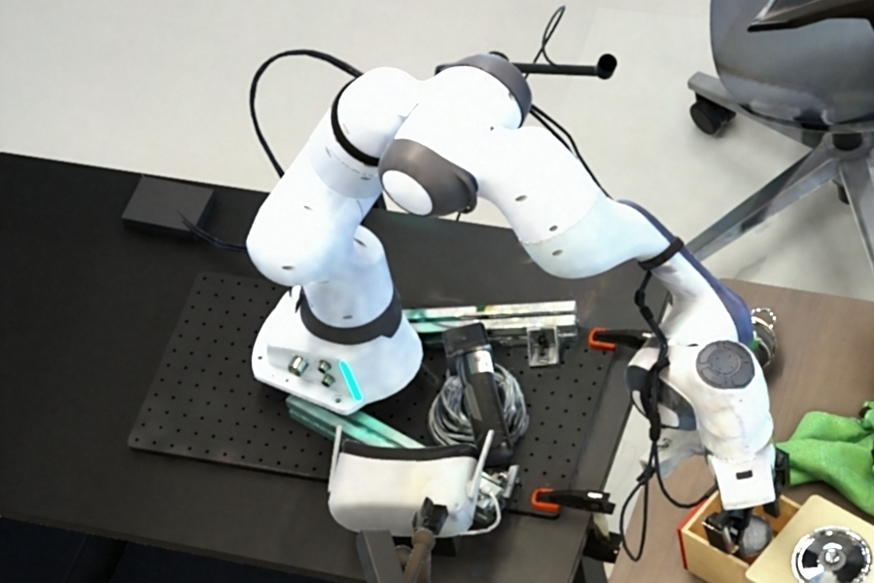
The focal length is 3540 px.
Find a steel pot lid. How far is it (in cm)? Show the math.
Position in the image: (815, 557)
Endpoints: (797, 578), (867, 543)
Span in the image = √((867 - 797)² + (578 - 543)²) = 78 px
Actual span ≈ 9.8 cm
Depth = focal length · actual span / span in the image = 3540 · 9.8 / 78 = 444.8 cm
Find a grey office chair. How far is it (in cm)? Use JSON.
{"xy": [851, 24], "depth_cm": 524.5}
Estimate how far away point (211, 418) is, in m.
4.696
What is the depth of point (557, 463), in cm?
459.2
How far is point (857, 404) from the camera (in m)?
4.613
